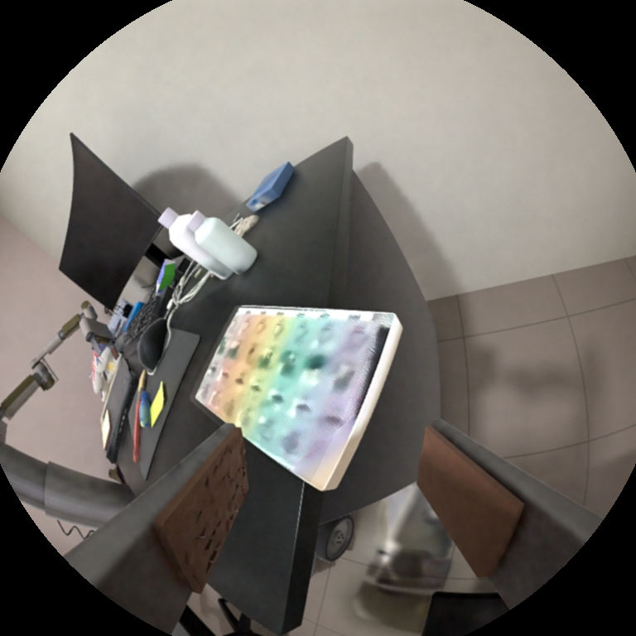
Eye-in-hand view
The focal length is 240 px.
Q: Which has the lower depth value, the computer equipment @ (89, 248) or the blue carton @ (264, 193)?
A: blue carton
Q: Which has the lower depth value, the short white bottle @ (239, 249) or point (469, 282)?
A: short white bottle @ (239, 249)
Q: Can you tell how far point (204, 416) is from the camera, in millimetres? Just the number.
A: 223
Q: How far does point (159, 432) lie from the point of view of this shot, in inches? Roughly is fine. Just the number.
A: 11
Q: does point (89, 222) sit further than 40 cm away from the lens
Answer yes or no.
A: yes
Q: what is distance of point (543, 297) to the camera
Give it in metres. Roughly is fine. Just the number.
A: 0.63
